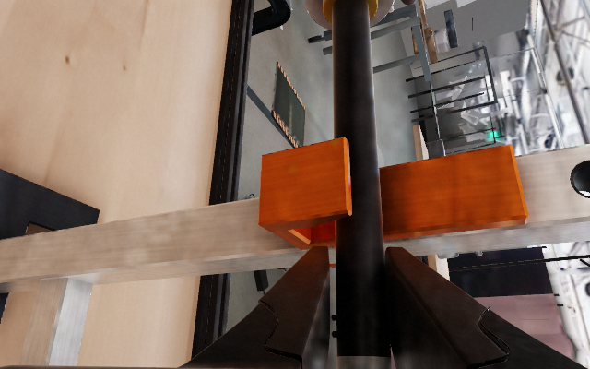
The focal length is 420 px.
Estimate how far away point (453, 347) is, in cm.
6.0
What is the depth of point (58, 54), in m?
0.271
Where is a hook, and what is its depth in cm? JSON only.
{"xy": [481, 203], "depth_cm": 10.3}
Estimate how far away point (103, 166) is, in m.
0.290
